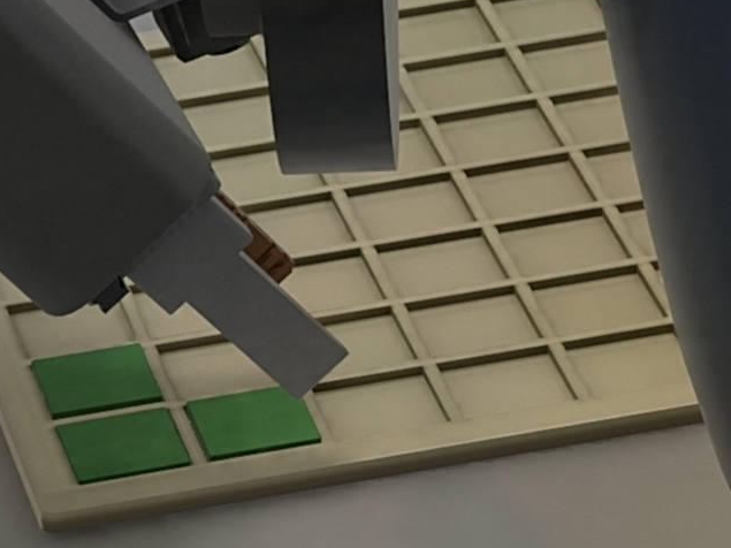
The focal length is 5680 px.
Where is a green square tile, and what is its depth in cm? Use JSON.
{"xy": [141, 441], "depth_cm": 125.1}
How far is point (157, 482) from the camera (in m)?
1.238
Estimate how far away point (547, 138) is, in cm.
136.2
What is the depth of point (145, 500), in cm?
123.4
